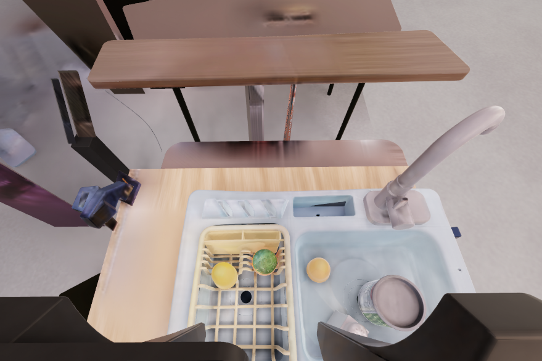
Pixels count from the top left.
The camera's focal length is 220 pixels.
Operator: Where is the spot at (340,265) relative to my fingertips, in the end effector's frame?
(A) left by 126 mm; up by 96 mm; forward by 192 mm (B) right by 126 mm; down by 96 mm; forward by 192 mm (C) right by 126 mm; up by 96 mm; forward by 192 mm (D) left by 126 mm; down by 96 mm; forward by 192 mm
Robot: (B)
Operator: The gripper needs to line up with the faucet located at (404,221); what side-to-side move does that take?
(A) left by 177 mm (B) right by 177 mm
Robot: (B)
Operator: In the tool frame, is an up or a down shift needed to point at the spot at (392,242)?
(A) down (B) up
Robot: (A)
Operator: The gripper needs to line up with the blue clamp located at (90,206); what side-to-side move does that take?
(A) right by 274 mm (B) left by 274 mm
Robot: (B)
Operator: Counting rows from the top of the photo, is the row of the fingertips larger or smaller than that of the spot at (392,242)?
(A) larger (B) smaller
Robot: (A)
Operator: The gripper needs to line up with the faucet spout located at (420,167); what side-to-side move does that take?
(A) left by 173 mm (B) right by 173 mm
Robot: (B)
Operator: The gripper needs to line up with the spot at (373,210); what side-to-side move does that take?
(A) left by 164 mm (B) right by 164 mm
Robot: (B)
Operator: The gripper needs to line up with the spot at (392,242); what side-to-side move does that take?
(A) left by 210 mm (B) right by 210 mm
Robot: (B)
